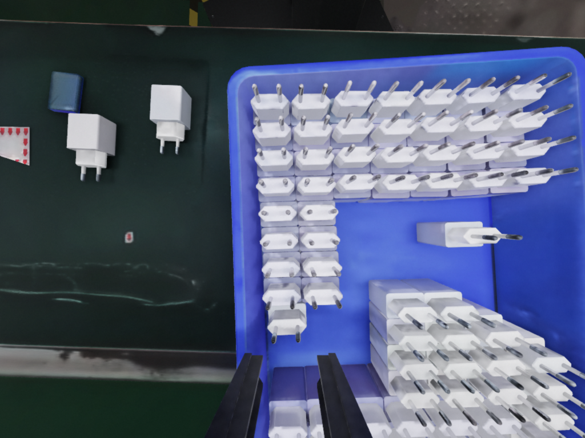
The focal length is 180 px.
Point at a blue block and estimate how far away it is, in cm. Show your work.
Pixel: (71, 88)
Edge pixels: (63, 112), (68, 73)
Span in the image = sqrt((68 - 63)**2 + (112 - 73)**2) = 39 px
True span ~ 5.1 cm
Distance from the camera = focal length * true span / span in the image = 180 * 5.1 / 39 = 23.5 cm
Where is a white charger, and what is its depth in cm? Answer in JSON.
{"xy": [428, 157], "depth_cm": 16.3}
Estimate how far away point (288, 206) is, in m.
0.16
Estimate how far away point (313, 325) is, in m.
0.22
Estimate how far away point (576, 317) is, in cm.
16.1
